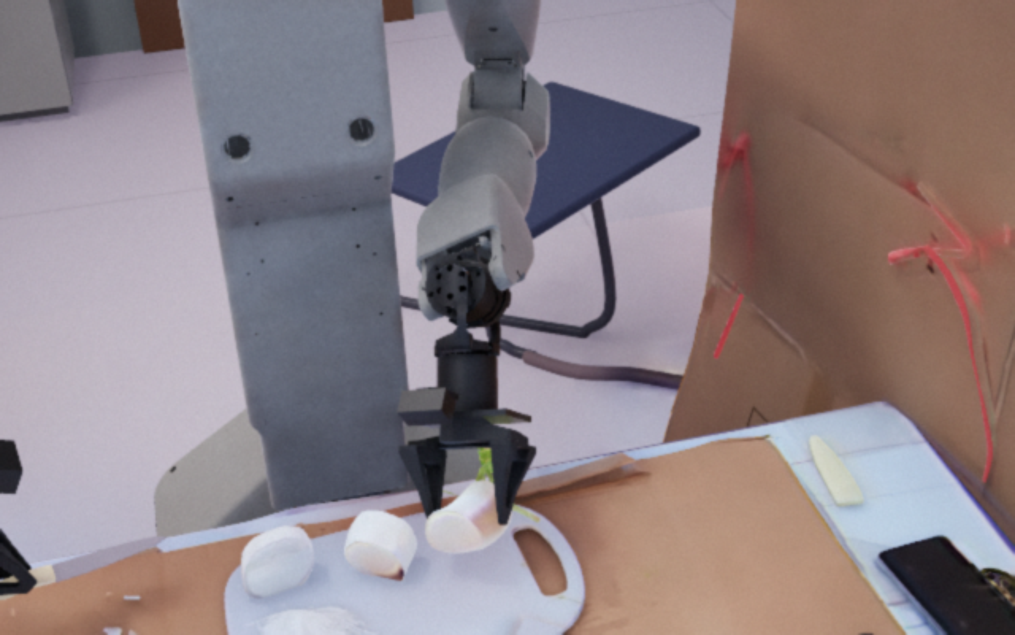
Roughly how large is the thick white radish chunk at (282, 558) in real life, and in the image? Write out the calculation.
True span ≈ 6.7 cm
Opposite edges: (241, 572), (312, 549)
Span in the image = √((312 - 241)² + (572 - 549)²) = 75 px
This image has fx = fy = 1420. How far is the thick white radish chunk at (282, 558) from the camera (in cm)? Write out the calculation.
Depth = focal length · true span / span in the image = 1420 · 6.7 / 75 = 126.9 cm
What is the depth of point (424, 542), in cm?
135.6
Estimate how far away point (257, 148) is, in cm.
136.5
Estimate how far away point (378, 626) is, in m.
1.265
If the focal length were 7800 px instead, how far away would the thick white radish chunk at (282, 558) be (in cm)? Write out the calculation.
Depth = focal length · true span / span in the image = 7800 · 6.7 / 75 = 696.8 cm
